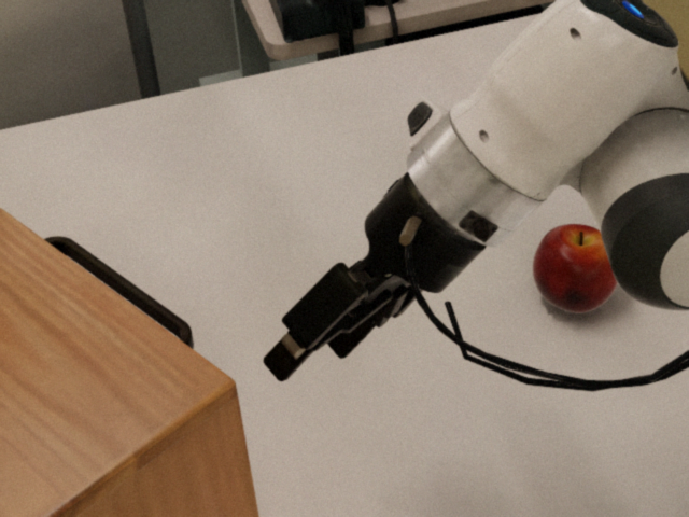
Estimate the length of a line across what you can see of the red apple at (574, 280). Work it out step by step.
Real size ≈ 8.6 cm
Edges: (557, 226), (585, 312)
Size in the image = √((585 − 557)² + (312 − 226)²) = 90 px
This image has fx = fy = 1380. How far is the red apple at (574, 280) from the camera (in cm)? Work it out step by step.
Depth = focal length × real size / size in the image = 1380 × 8.6 / 90 = 131.9 cm
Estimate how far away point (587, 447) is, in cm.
121.1
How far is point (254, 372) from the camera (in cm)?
130.3
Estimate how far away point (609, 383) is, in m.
0.87
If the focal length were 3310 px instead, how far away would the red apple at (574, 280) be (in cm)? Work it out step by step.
Depth = focal length × real size / size in the image = 3310 × 8.6 / 90 = 316.3 cm
